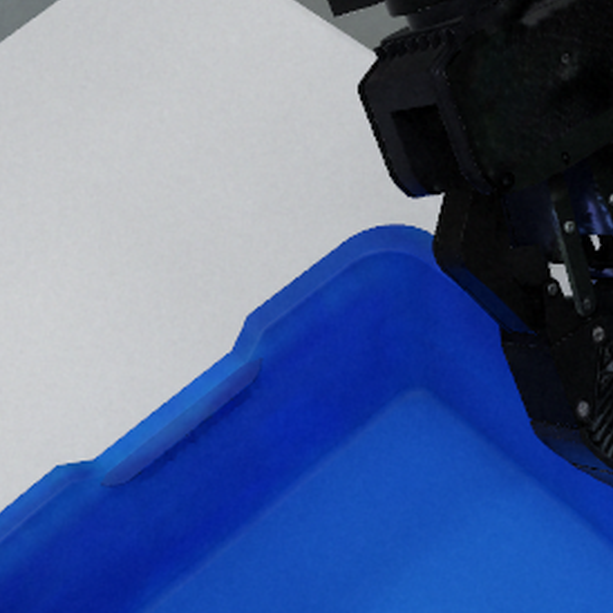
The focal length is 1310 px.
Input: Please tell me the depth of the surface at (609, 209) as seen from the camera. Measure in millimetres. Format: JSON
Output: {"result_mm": 420}
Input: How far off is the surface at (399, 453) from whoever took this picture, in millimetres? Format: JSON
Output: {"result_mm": 538}
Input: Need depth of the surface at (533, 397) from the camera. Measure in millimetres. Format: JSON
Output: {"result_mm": 432}
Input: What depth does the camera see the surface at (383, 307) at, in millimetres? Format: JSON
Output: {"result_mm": 522}
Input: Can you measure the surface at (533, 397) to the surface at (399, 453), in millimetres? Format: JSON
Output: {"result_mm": 116}
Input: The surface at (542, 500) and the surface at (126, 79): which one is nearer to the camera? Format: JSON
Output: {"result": "surface at (542, 500)"}
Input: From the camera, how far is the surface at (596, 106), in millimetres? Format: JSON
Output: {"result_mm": 399}
